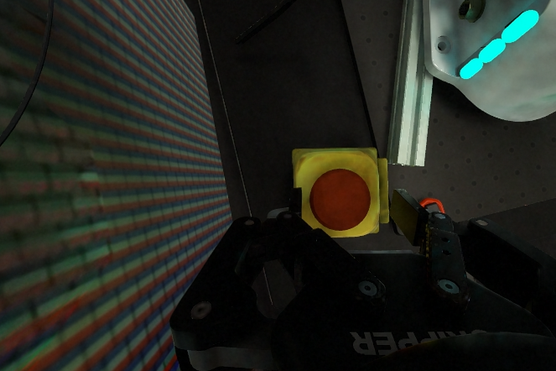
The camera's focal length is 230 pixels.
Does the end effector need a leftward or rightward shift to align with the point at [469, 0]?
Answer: right
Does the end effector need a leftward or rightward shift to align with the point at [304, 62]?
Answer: left
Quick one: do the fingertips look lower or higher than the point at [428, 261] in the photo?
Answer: higher
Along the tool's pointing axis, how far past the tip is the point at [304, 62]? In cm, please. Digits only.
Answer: 13.3
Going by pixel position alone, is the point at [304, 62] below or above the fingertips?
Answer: above
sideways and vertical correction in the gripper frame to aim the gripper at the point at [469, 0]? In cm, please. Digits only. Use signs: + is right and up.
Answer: (10.0, 14.0)
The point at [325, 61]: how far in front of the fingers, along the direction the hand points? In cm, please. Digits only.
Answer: 13.4
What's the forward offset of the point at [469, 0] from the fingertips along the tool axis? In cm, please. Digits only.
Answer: 5.5
